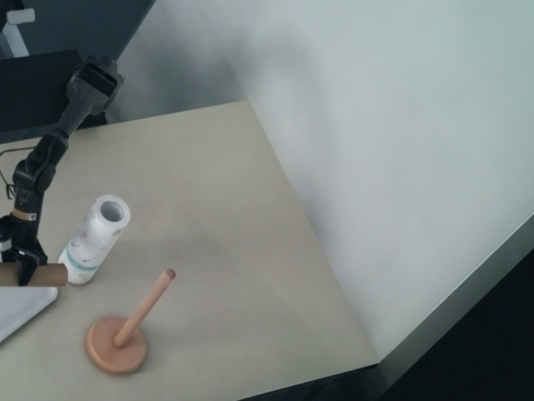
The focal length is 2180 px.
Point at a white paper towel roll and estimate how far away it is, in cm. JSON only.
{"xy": [101, 219], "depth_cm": 443.9}
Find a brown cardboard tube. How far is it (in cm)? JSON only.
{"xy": [3, 273], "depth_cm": 437.5}
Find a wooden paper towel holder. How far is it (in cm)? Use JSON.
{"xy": [122, 344], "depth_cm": 455.0}
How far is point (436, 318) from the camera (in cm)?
462.4
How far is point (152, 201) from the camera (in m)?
4.824
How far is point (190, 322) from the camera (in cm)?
469.3
